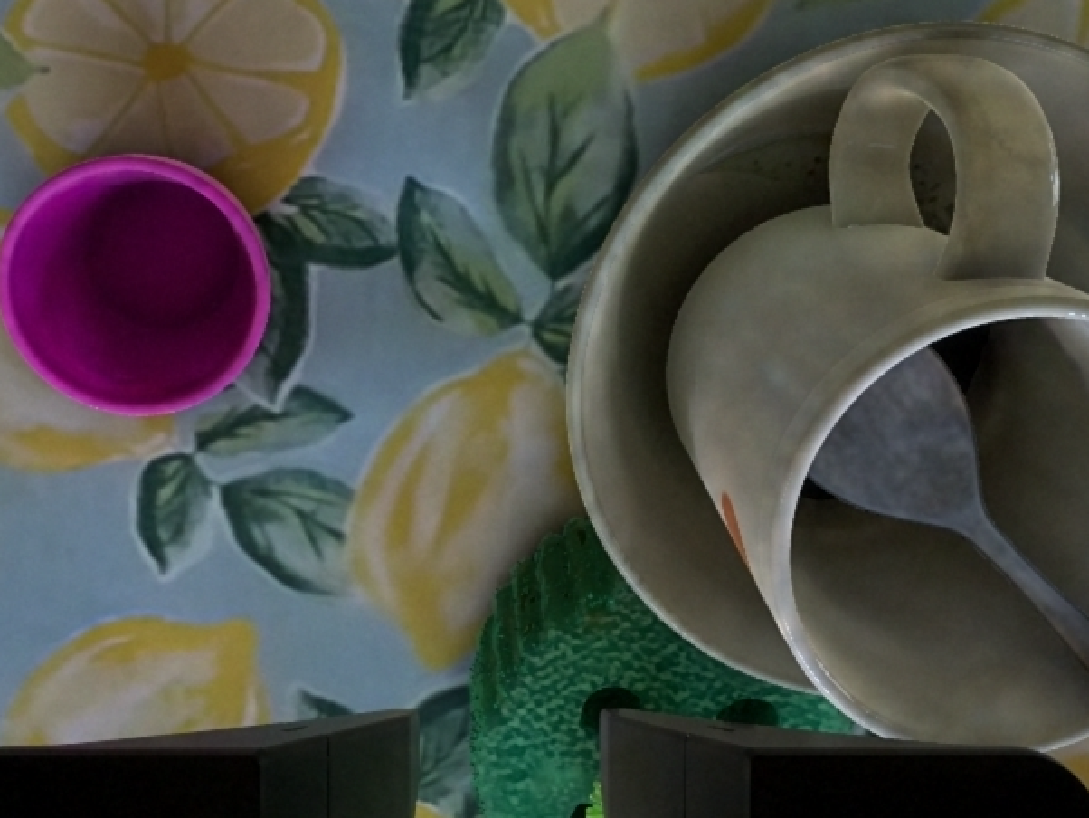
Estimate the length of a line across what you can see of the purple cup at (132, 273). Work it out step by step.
Real span ≈ 5.9 cm
Opposite edges: (132, 153), (132, 413)
Span in the image = 413 - 153 = 260 px
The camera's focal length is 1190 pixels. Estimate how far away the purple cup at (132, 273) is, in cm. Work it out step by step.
Depth = focal length * real span / span in the image = 1190 * 5.9 / 260 = 27.0 cm
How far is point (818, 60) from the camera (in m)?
0.22
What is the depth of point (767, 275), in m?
0.25
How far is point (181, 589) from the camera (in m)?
0.32
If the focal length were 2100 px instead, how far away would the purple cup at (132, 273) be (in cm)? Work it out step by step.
Depth = focal length * real span / span in the image = 2100 * 5.9 / 260 = 47.7 cm
